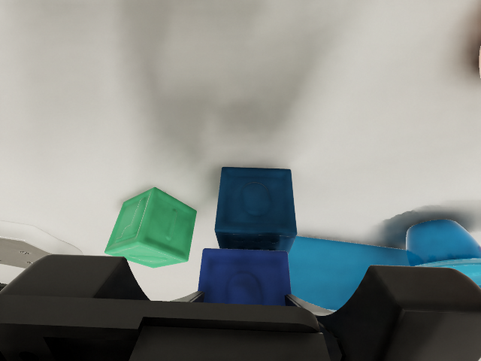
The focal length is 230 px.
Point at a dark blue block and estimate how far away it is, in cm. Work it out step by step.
Position in the image: (255, 223)
Endpoints: (217, 205), (295, 212)
Apparent size = √((295 - 217)² + (212 - 205)²) = 78 px
True size ≈ 5.3 cm
Distance = focal length × true size / apparent size = 230 × 5.3 / 78 = 15.6 cm
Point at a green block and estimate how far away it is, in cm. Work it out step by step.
Position in the image: (161, 218)
Endpoints: (118, 216), (192, 239)
Apparent size = √((192 - 118)² + (239 - 216)²) = 77 px
True size ≈ 7.5 cm
Distance = focal length × true size / apparent size = 230 × 7.5 / 77 = 22.4 cm
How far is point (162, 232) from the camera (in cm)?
20.4
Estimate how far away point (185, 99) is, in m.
0.135
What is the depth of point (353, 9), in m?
0.095
